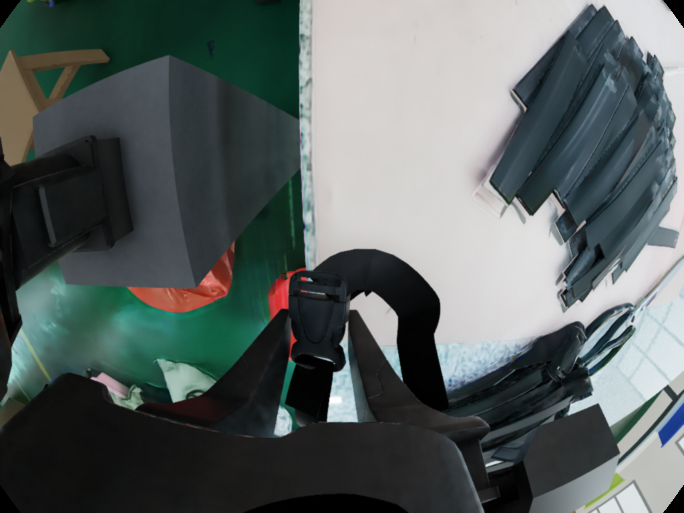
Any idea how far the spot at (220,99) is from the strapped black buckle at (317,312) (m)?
0.185

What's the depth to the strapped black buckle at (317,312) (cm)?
11.4

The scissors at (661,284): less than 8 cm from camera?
no

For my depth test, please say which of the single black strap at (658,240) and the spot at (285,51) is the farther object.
spot at (285,51)

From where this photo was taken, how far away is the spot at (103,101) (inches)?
4.3

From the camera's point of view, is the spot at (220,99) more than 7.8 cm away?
yes

